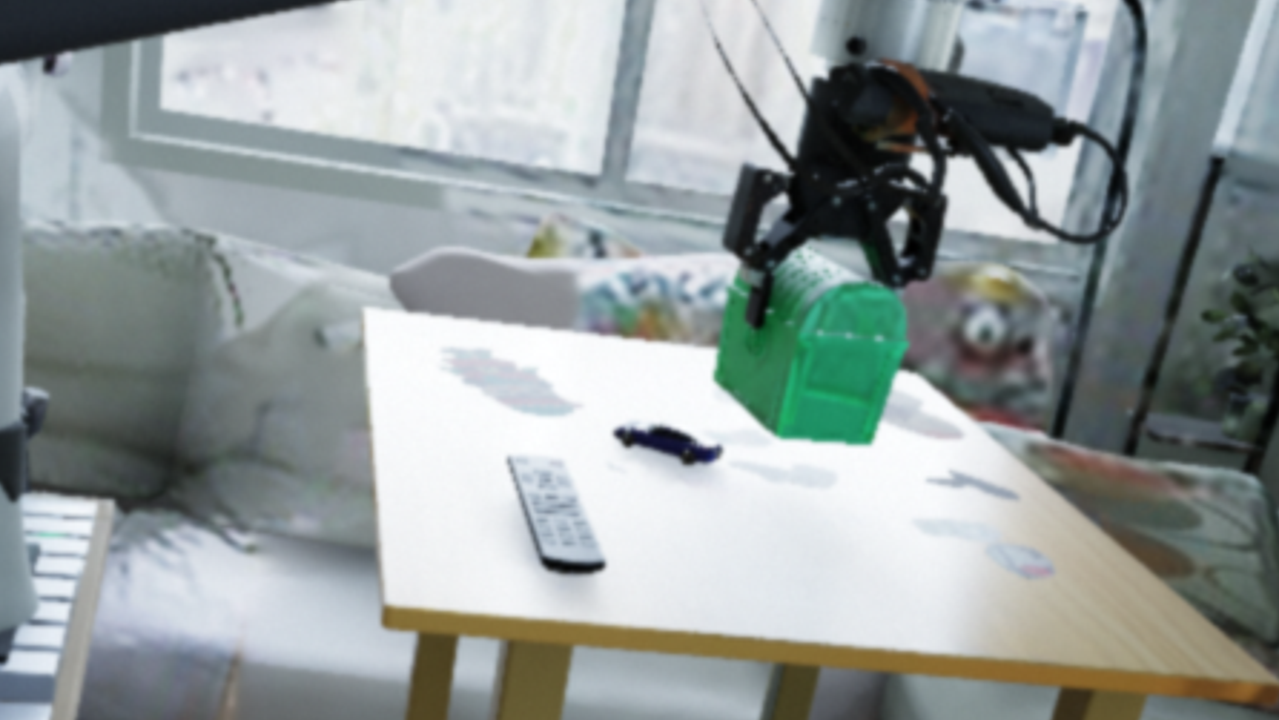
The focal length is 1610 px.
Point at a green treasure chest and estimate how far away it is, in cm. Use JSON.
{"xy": [818, 328], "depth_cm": 102.4}
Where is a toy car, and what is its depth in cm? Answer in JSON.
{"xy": [689, 451], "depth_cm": 109.6}
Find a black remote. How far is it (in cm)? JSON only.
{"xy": [560, 512], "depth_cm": 93.2}
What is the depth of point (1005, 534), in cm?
106.7
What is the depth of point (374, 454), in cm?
102.8
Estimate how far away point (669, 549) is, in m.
0.951
